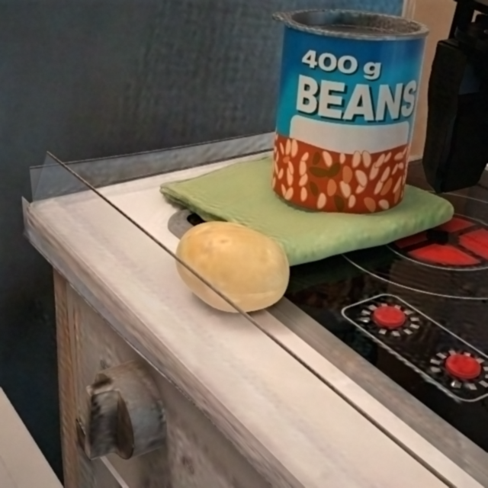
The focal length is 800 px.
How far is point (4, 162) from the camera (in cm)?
46.4
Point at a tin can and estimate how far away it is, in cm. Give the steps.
Location: (327, 79)
Endpoints: (339, 212), (354, 39)
Span in the image = sqrt((354 - 339)^2 + (212 - 39)^2) = 174 px
Real span ≈ 7.7 cm
Depth = focal length * real span / span in the image = 800 * 7.7 / 174 = 35.4 cm
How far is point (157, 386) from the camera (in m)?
0.34
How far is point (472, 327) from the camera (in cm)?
30.8
